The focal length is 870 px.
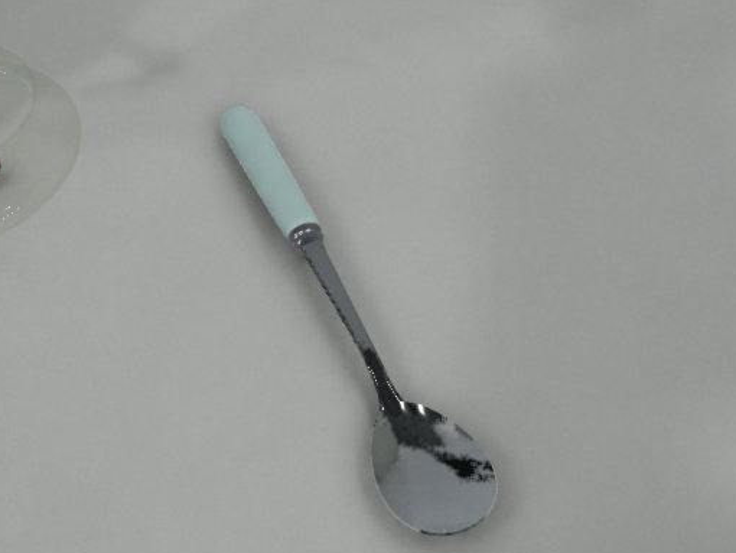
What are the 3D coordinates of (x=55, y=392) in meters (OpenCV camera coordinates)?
(-0.081, 0.030, 0.222)

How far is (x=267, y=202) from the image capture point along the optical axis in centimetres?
25.4

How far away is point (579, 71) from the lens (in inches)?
12.34

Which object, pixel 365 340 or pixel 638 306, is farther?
pixel 638 306

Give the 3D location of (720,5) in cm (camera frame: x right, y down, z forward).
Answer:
(13.4, -10.4, 34.2)

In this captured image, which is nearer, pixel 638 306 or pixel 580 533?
pixel 580 533

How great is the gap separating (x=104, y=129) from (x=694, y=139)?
7.67 inches

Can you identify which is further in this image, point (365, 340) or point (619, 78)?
point (619, 78)

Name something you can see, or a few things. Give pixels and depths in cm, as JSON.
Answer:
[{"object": "spoon", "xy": [425, 491], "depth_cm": 20.7}]

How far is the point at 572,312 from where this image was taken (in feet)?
0.806

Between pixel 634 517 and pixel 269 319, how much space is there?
4.02 inches

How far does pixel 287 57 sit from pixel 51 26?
0.095m

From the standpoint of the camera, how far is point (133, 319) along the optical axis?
9.36 inches

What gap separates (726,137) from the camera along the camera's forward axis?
0.293 metres

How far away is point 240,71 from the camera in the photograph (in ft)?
1.013

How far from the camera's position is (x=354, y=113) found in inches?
11.65

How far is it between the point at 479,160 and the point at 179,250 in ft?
0.328

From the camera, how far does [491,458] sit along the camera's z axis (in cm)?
21.7
